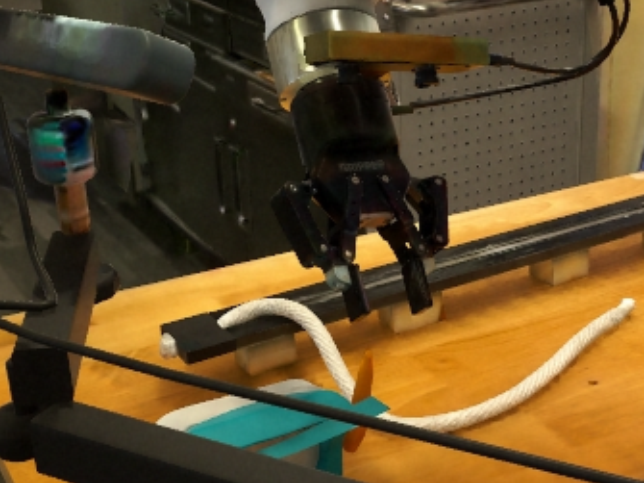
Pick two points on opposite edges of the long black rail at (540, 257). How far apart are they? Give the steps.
Physical span ≈ 7.0 cm
Endpoints: (531, 225), (548, 284)
Span in the image = √((548 − 531)² + (284 − 225)²) = 61 px
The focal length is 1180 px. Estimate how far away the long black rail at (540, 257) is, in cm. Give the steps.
Depth = focal length × physical span / span in the image = 1180 × 7.0 / 61 = 135.4 cm
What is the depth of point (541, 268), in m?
1.352
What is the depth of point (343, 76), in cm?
81.2
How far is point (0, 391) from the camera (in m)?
1.140
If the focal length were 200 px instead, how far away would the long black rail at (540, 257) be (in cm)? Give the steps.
Depth = focal length × physical span / span in the image = 200 × 7.0 / 61 = 23.0 cm
